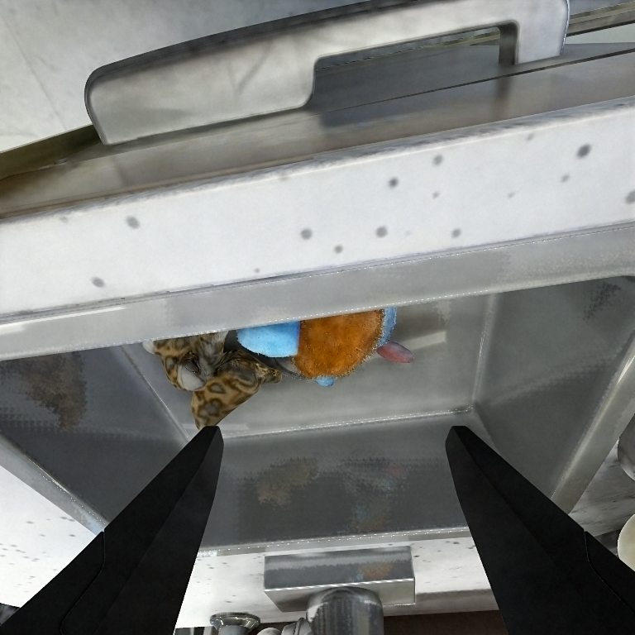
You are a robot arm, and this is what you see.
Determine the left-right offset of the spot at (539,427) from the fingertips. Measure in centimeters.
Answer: Right: 10.1 centimeters.
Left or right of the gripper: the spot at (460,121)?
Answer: Right.
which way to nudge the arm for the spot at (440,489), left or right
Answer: Right.
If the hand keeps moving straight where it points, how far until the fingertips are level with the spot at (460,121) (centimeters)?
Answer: 5.0 centimeters.
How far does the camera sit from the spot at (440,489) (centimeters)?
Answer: 20.4 centimeters.
